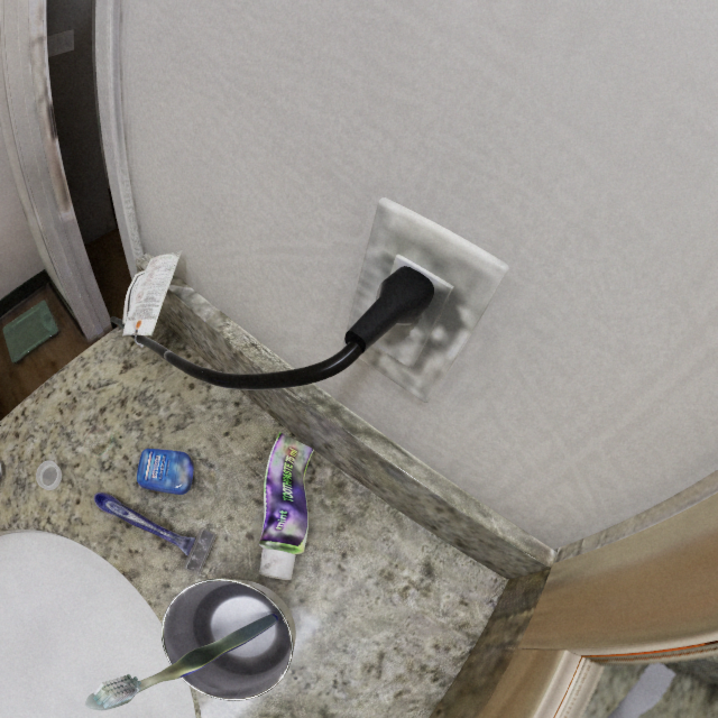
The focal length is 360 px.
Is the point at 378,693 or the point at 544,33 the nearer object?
the point at 544,33

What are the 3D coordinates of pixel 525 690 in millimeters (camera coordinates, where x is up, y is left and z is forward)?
(-215, -108, 146)

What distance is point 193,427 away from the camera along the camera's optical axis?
34.4 centimetres

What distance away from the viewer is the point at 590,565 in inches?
7.57

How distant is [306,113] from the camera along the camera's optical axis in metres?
0.16

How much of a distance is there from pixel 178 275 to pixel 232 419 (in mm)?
170

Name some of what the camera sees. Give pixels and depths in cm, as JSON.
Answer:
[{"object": "purple razor", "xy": [202, 554], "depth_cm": 26.2}, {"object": "black power cord", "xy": [403, 284], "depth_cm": 16.8}, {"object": "toothbrush", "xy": [189, 664], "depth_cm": 13.5}, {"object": "clear cap", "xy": [51, 480], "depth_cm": 26.3}, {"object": "blue floss box", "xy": [165, 472], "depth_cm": 29.0}]

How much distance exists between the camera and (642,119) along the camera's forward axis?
81mm

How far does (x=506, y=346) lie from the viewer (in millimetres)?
180

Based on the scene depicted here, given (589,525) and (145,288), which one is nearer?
(589,525)

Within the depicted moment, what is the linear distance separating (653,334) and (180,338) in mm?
453

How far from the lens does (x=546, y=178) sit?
0.392ft

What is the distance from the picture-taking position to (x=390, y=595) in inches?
11.02

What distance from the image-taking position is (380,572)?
0.29 metres

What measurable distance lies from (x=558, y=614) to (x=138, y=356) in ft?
1.60

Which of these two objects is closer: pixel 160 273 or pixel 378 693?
pixel 378 693

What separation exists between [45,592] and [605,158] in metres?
0.62

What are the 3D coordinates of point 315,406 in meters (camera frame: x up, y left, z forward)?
(-0.040, 0.036, 0.303)
